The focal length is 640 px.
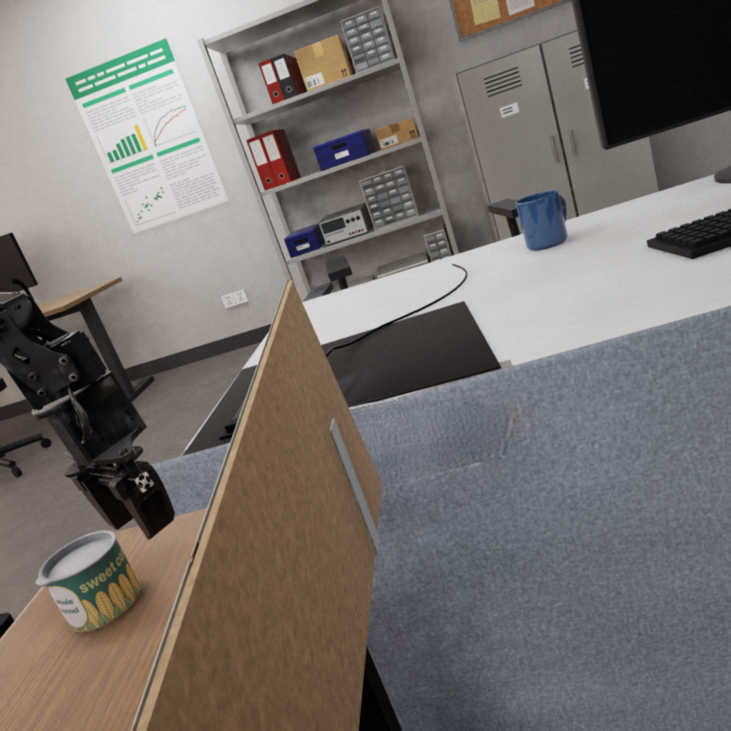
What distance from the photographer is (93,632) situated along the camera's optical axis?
1.782 feet

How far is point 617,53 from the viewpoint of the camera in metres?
1.176

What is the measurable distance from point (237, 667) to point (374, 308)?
987 mm

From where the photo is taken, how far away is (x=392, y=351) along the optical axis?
0.935 m

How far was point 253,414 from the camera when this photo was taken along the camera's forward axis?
366 mm

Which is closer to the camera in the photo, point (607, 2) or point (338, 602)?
point (338, 602)

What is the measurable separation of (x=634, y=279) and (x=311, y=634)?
72.2 centimetres

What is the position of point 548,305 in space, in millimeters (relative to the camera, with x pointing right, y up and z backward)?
(258, 84, -909)

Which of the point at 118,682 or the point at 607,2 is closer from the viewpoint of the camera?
the point at 118,682

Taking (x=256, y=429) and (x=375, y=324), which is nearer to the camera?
(x=256, y=429)

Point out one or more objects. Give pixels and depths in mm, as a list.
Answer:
- blue mug [551,231]: 1203 mm
- corn can [106,584]: 543 mm
- keyboard [717,227]: 930 mm

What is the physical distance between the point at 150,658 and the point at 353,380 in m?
0.461

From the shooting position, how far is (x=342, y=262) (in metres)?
2.048

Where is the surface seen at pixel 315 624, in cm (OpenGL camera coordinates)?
(-2.8, -14.9, -37.0)

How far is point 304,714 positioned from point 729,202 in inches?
44.09

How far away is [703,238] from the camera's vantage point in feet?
2.962

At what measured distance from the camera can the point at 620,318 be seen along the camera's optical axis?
78.0 cm

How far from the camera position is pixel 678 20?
3.762ft
